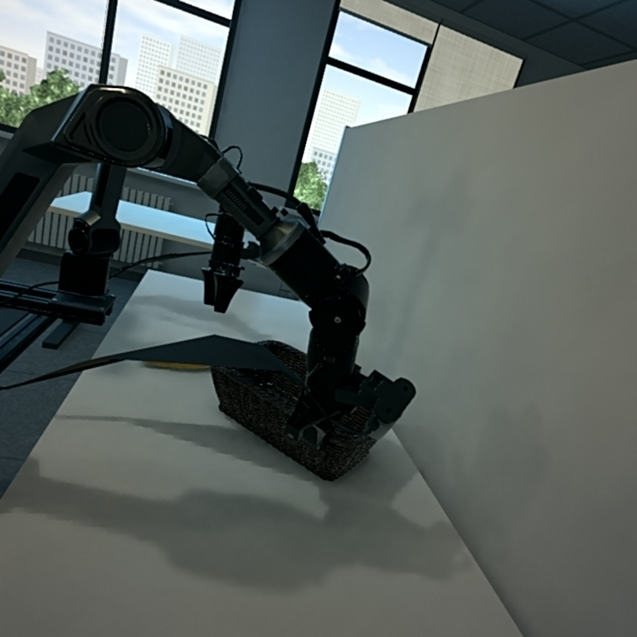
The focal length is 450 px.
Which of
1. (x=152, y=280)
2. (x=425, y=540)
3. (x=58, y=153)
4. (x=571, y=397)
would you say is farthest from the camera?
(x=152, y=280)

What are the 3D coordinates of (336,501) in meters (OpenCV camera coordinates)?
(0.024, 0.246, 0.608)

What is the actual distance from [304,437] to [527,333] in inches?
12.91

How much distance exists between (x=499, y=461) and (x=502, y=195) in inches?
15.97

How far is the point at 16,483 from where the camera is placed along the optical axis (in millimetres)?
490

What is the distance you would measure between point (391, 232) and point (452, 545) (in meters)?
0.729

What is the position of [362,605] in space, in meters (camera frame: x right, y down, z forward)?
(0.045, 0.294, 0.463)

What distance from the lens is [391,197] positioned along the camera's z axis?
116.2cm

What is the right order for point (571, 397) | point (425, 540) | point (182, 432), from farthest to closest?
point (182, 432) → point (425, 540) → point (571, 397)

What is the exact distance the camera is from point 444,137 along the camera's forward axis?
3.106 ft

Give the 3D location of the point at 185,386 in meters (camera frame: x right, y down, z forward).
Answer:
(-0.233, 0.118, 0.791)

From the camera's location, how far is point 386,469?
2.342 ft

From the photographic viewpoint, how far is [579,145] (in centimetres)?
58.3

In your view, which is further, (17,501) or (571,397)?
(571,397)

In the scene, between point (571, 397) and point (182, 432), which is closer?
point (571, 397)

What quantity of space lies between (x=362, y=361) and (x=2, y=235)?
0.847 metres

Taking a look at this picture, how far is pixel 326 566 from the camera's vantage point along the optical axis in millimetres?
498

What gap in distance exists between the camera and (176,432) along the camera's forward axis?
0.656 m

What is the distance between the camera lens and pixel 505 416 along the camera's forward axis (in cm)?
61.4

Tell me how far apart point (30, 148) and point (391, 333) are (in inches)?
29.95

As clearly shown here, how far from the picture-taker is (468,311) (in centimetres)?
74.4

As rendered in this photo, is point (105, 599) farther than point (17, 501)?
No

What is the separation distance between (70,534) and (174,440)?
199 millimetres
